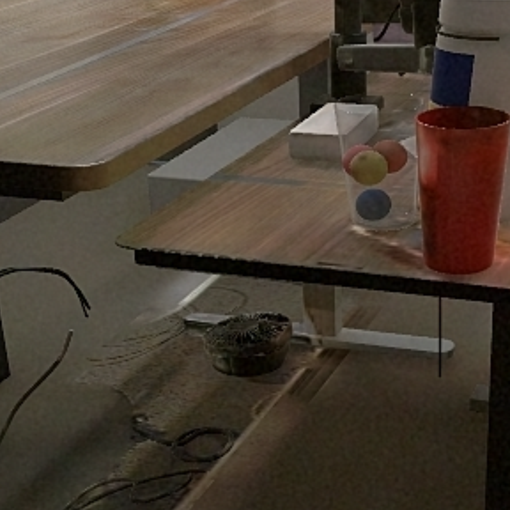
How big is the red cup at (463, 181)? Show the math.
True size ≈ 14.4 cm
Edge pixels: (463, 106), (463, 274)
Apparent size = 274 − 106 = 168 px
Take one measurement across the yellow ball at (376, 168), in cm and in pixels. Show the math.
True size ≈ 5.2 cm
Edge pixels: (343, 168), (399, 168)
Apparent size = 399 − 343 = 56 px
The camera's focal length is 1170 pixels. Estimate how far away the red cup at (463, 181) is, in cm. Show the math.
Distance from the camera = focal length × true size ÷ apparent size = 1170 × 14.4 ÷ 168 = 100.3 cm
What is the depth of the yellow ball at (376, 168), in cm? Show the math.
Distance from the camera = focal length × true size ÷ apparent size = 1170 × 5.2 ÷ 56 = 108.6 cm
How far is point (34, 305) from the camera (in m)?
3.04
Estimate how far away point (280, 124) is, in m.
3.54
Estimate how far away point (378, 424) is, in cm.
240.8
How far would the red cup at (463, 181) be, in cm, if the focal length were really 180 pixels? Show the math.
Distance from the camera = focal length × true size ÷ apparent size = 180 × 14.4 ÷ 168 = 15.4 cm
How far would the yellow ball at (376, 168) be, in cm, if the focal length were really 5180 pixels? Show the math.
Distance from the camera = focal length × true size ÷ apparent size = 5180 × 5.2 ÷ 56 = 481.0 cm
